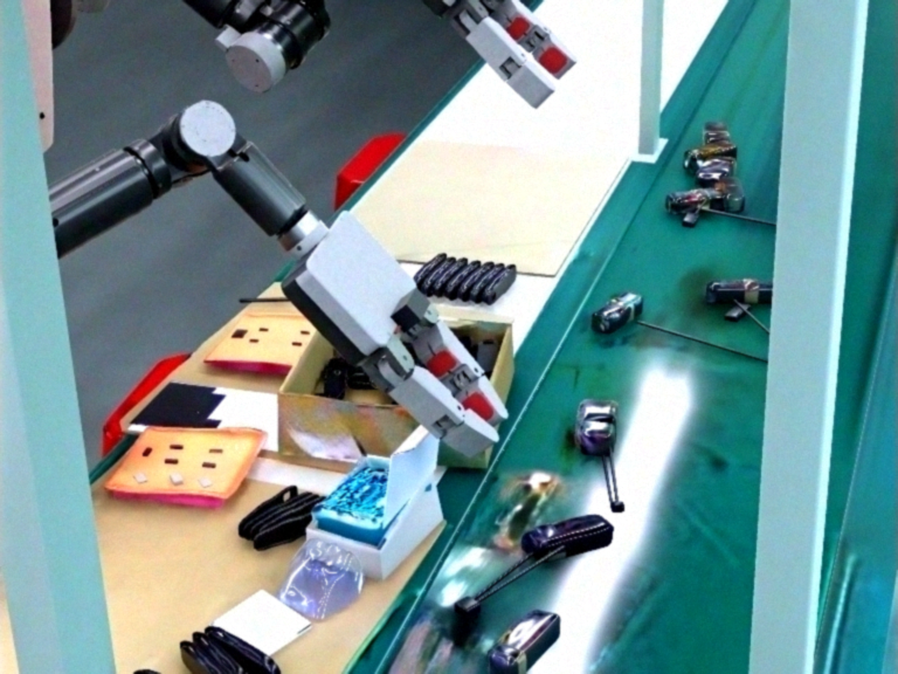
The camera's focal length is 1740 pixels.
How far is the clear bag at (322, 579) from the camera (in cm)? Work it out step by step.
Actual span ≈ 7.9 cm
Edges: (290, 563), (356, 597)
Span in the image = sqrt((356 - 290)^2 + (597 - 563)^2) = 74 px
Depth = focal length * actual span / span in the image = 1740 * 7.9 / 74 = 185.8 cm
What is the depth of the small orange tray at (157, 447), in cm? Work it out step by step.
Actual span ≈ 15.5 cm
Edges: (118, 466), (250, 467)
Span in the image = sqrt((250 - 118)^2 + (467 - 466)^2) = 132 px
Depth = focal length * actual span / span in the image = 1740 * 15.5 / 132 = 204.3 cm
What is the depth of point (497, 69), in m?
2.14
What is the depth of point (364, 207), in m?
2.74
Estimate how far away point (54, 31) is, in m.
2.11
